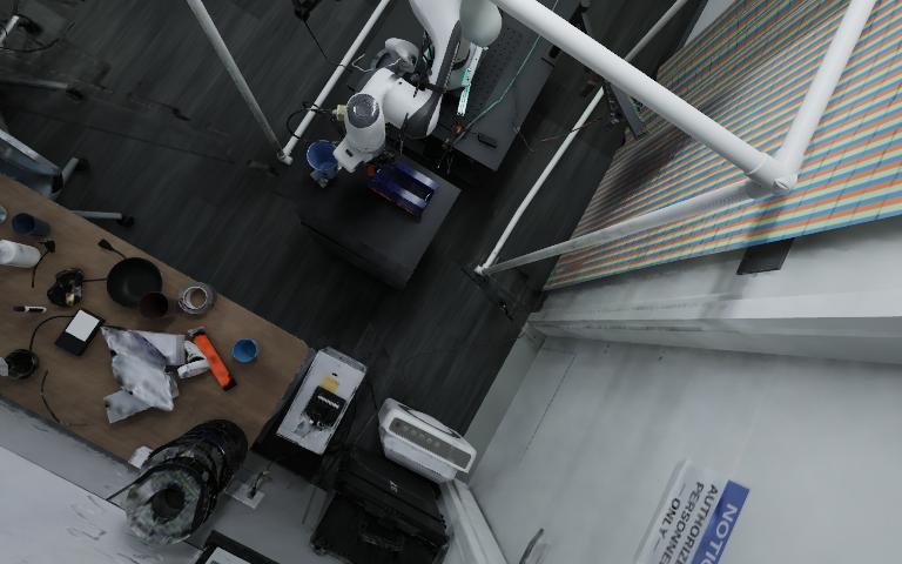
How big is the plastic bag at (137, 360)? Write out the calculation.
True size ≈ 26.0 cm
Edges: (129, 329), (151, 406)
Size in the image = √((151 − 129)² + (406 − 329)²) = 80 px
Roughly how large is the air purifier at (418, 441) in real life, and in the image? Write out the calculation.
True size ≈ 42.5 cm
Edges: (379, 422), (469, 467)
Size in the image = √((469 − 379)² + (467 − 422)²) = 101 px
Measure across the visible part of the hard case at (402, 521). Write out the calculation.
True size ≈ 54.0 cm
Edges: (326, 494), (449, 538)
Size in the image = √((449 − 326)² + (538 − 494)²) = 131 px
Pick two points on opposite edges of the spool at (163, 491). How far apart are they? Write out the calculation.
True size ≈ 19.8 cm
Edges: (144, 472), (199, 527)
Size in the image = √((199 − 144)² + (527 − 472)²) = 78 px
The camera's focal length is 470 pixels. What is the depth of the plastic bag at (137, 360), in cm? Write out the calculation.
Distance from the camera = focal length × true size ÷ size in the image = 470 × 26.0 ÷ 80 = 152.8 cm
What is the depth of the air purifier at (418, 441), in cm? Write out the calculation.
Distance from the camera = focal length × true size ÷ size in the image = 470 × 42.5 ÷ 101 = 197.8 cm
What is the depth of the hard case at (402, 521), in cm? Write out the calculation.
Distance from the camera = focal length × true size ÷ size in the image = 470 × 54.0 ÷ 131 = 193.7 cm
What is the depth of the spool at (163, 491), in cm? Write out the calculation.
Distance from the camera = focal length × true size ÷ size in the image = 470 × 19.8 ÷ 78 = 119.3 cm
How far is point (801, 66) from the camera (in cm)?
128.7
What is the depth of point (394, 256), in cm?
149.3
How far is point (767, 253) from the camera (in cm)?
105.5
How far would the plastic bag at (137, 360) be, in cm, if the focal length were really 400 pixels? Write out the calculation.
Distance from the camera = focal length × true size ÷ size in the image = 400 × 26.0 ÷ 80 = 130.0 cm
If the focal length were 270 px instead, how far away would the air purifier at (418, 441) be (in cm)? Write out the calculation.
Distance from the camera = focal length × true size ÷ size in the image = 270 × 42.5 ÷ 101 = 113.6 cm
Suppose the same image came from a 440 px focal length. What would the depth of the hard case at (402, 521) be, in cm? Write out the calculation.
Distance from the camera = focal length × true size ÷ size in the image = 440 × 54.0 ÷ 131 = 181.4 cm
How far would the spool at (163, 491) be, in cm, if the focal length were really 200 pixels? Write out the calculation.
Distance from the camera = focal length × true size ÷ size in the image = 200 × 19.8 ÷ 78 = 50.8 cm
